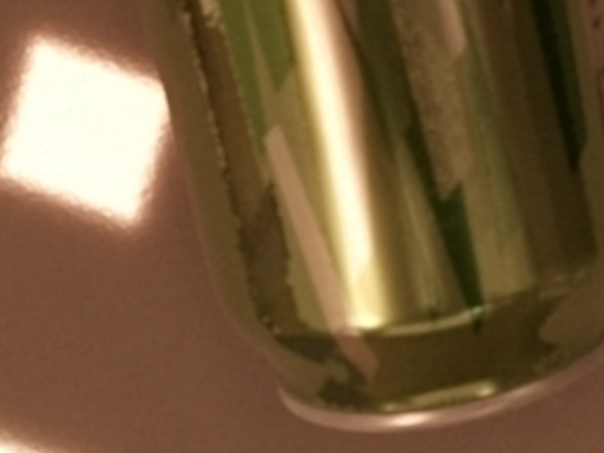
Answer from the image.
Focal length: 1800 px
Q1. Find the depth of the green soda can located at x=470, y=42. Reply in plain English.
A1. Estimated at 0.234 m.

Q2. Depth to the point at x=458, y=196, please. Reply in plain English.
A2. About 0.239 m from the camera.

Q3. Need depth of the point at x=355, y=34 from the camera. Reply in plain English.
A3. The point at x=355, y=34 sits about 0.232 m away.

Q4. what is distance of the point at x=374, y=45 to the camera
Reply in plain English.
A4. 0.232 m.

Q5. Which one is more distant from the lens: the point at x=133, y=263 or the point at x=458, y=290? Reply in plain English.
A5. The point at x=133, y=263 is further.

Q6. Estimate depth: the point at x=309, y=267. Reply in plain English.
A6. Close to 0.245 m.

Q7. If I'm looking through this camera, how far away is the point at x=508, y=344? Reply in plain English.
A7. That's 0.249 m.

